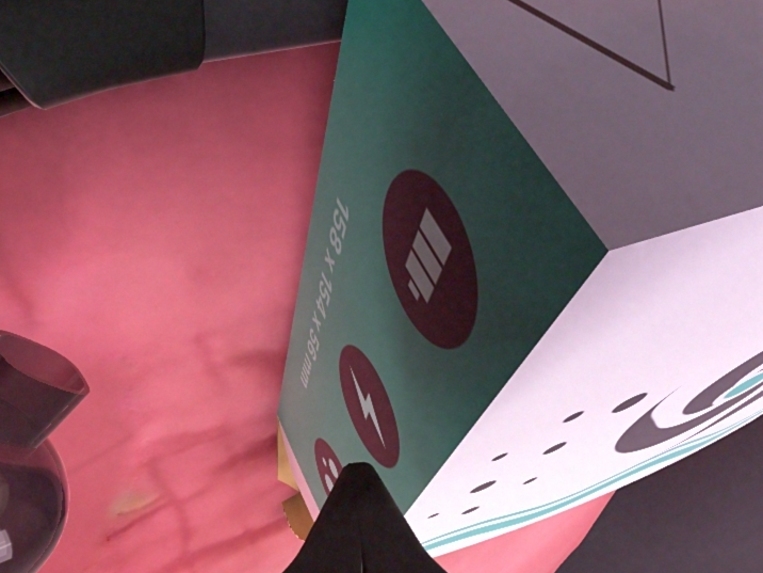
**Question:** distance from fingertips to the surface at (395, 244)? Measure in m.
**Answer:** Around 0.043 meters.

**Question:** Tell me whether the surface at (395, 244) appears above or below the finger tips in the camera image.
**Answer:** Above.

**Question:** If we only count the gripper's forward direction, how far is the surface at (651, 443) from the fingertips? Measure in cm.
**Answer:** Around 4.9 centimeters.

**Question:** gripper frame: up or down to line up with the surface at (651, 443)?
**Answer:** Down.

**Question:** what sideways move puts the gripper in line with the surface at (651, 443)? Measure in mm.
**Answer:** 77 millimeters right.

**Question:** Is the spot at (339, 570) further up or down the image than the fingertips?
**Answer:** Down.

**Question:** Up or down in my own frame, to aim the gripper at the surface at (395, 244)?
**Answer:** Up.

